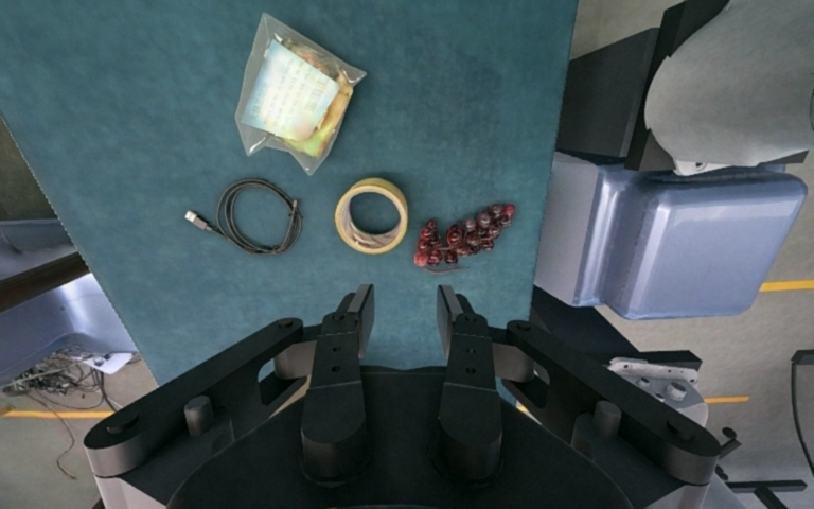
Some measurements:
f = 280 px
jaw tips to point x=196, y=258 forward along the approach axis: 29 cm
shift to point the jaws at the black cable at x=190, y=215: 31 cm left and 2 cm up
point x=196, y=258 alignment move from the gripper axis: 33 cm left and 5 cm down
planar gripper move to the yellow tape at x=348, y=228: 8 cm left and 0 cm up
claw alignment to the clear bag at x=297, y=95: 12 cm left and 15 cm up
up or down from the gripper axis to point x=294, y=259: down
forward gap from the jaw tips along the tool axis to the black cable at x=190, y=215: 27 cm
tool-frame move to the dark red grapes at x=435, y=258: 4 cm right, 4 cm down and 24 cm forward
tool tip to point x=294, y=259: 34 cm
